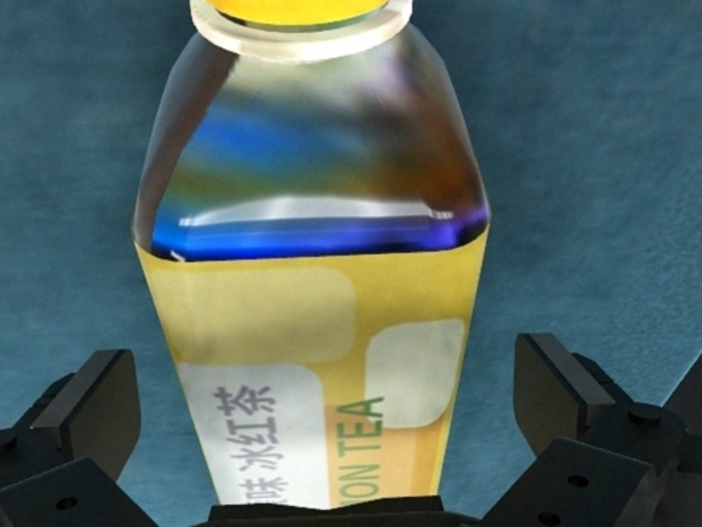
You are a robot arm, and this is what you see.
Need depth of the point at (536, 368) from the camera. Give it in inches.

about 5.2 inches

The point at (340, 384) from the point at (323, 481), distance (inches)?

about 1.5 inches

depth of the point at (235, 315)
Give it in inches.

about 4.0 inches

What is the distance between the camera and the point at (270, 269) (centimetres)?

about 9.5 centimetres

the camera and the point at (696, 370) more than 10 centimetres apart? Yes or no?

yes

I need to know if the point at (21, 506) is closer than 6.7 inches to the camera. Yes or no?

yes

